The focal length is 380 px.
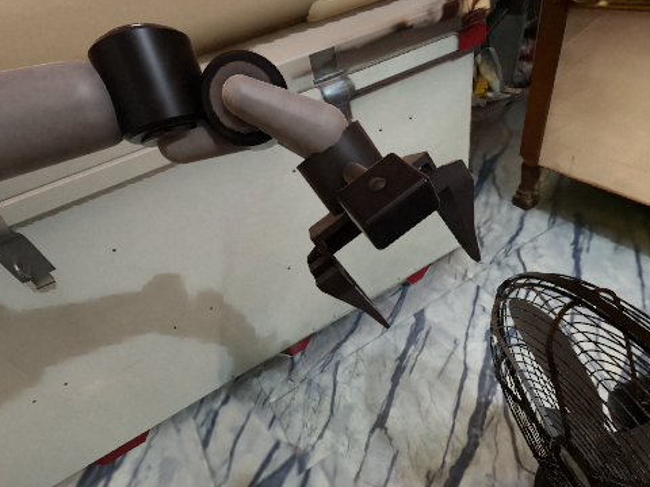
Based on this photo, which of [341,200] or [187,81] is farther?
[187,81]

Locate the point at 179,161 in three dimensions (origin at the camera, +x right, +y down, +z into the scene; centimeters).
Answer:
(-10.0, -5.6, 27.9)

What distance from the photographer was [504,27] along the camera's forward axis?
1.652m

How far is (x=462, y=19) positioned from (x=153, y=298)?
2.633ft

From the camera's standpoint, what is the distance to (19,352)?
0.664 metres

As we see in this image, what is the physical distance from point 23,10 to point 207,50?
0.254 metres

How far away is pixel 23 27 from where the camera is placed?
1.943 feet

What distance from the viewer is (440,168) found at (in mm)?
266

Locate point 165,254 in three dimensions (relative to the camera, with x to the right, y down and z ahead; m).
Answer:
(-0.281, 0.023, 0.705)

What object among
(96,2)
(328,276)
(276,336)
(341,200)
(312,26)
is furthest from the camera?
(276,336)

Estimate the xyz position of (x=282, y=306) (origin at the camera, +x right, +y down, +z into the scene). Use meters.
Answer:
(-0.098, 0.151, 0.902)

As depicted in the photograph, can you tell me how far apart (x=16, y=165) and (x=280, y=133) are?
0.164 metres

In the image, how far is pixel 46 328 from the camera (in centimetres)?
66.6

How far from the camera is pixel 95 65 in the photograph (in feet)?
0.834

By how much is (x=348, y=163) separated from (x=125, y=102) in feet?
0.465

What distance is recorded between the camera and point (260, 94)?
0.795 feet

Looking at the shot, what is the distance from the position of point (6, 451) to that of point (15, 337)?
27.4 centimetres

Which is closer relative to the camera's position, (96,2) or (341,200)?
(341,200)

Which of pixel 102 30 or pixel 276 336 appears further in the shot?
pixel 276 336

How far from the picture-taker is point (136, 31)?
0.798ft

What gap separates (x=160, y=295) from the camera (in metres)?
0.738

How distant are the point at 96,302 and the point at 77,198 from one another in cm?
19.7

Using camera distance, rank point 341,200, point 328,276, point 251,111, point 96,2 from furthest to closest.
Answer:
point 96,2 → point 328,276 → point 251,111 → point 341,200
